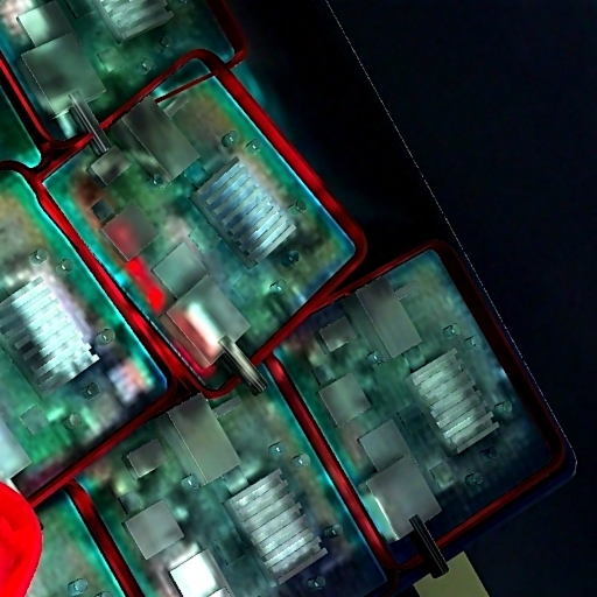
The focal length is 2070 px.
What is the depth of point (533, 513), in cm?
154.5
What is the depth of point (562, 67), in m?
1.701
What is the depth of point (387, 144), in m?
1.036
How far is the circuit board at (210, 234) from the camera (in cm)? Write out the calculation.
Actual span ≈ 12.1 cm
Edges: (116, 121), (284, 322)
Apparent span = √((284 - 116)² + (322 - 121)²) = 262 px
Distance = focal length · actual span / apparent span = 2070 · 12.1 / 262 = 95.6 cm
